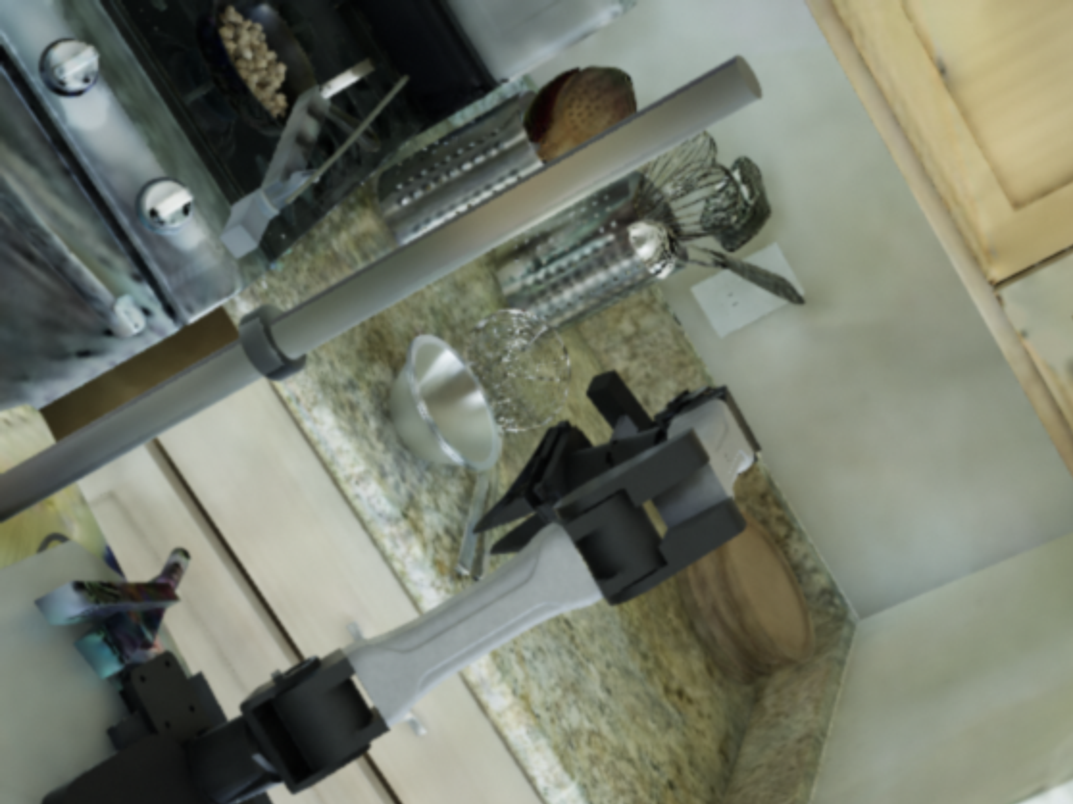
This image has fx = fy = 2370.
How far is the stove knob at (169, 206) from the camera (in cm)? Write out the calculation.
Real size ≈ 4.3 cm
Endpoints: (142, 195), (190, 215)
Size in the image = √((190 - 142)² + (215 - 195)²) = 52 px
Distance from the camera = focal length × real size / size in the image = 2370 × 4.3 / 52 = 196.0 cm
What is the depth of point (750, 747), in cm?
259.6
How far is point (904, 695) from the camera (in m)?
2.546
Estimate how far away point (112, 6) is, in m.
2.057
